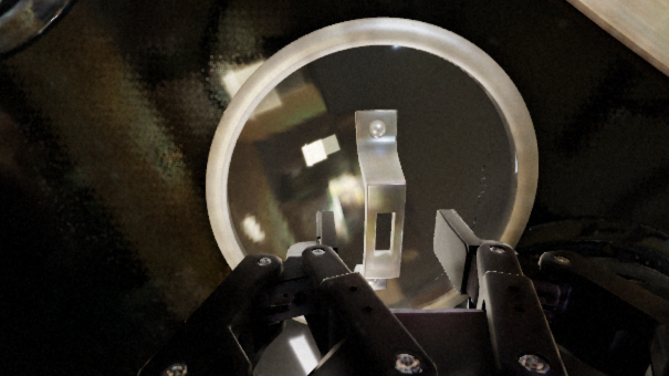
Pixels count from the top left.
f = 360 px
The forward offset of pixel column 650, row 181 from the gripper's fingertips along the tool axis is 0.039 m.
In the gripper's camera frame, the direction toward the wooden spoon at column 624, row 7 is up.
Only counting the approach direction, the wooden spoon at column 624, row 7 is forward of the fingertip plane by 0.031 m.
